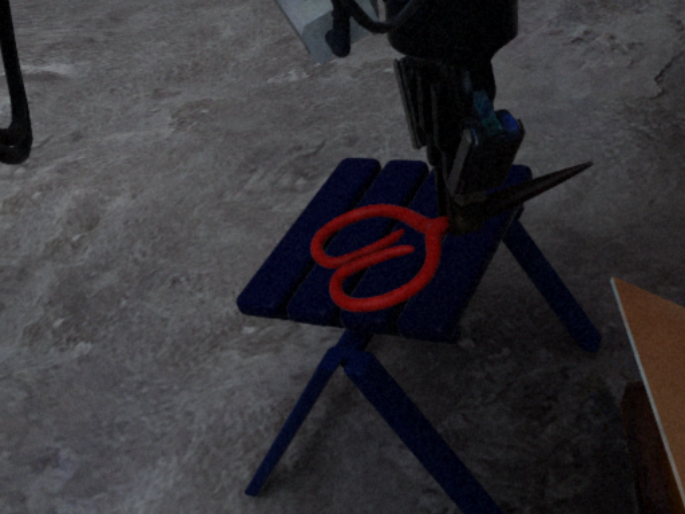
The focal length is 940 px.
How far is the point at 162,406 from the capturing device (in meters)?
1.108

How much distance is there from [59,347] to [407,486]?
1.804ft

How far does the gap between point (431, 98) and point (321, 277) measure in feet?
0.957

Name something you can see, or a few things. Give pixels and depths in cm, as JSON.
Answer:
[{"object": "red handled scissors", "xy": [365, 254], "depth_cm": 61.4}, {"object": "blue stool", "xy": [419, 317], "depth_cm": 74.5}]

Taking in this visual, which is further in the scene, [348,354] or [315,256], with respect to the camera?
[348,354]

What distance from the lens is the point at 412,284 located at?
0.574m

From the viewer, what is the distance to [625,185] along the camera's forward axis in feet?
4.039

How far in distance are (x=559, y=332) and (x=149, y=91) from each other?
1.084 metres

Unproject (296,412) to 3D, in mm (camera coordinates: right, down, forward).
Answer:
(-41, 136, 827)

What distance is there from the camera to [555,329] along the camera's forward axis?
105.5 cm

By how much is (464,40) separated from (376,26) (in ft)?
0.425

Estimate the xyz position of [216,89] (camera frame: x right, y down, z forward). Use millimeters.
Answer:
(-239, -317, 1776)

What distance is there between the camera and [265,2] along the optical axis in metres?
2.075

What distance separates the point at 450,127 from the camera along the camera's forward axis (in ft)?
1.828

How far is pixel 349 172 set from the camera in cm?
94.5

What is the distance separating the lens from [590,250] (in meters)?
1.147
